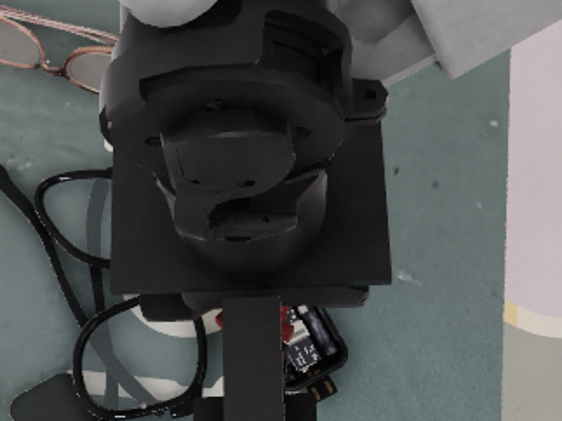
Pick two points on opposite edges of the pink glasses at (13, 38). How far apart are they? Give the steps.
Physical span ≈ 3.0 cm
Edges: (6, 64), (23, 10)
Span in the image = √((23 - 6)² + (64 - 10)²) = 57 px
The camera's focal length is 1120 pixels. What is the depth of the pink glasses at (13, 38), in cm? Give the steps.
Distance from the camera = focal length × physical span / span in the image = 1120 × 3.0 / 57 = 58.9 cm
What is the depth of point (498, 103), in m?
0.606
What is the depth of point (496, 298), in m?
0.566
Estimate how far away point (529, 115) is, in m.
0.604
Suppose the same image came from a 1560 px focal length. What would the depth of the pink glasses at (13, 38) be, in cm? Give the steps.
Distance from the camera = focal length × physical span / span in the image = 1560 × 3.0 / 57 = 82.1 cm
